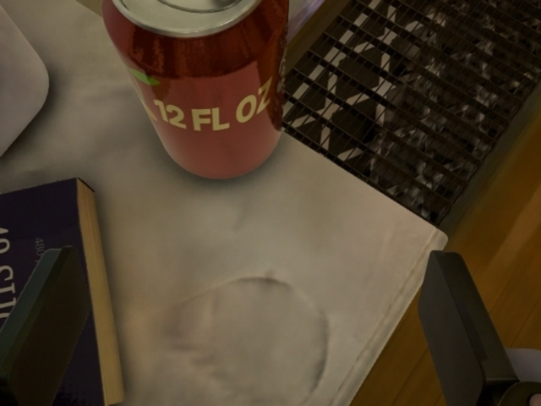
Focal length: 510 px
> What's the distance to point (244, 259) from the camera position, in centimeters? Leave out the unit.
25.7
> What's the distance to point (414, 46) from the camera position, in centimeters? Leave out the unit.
109.0
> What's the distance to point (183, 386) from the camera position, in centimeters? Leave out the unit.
24.0
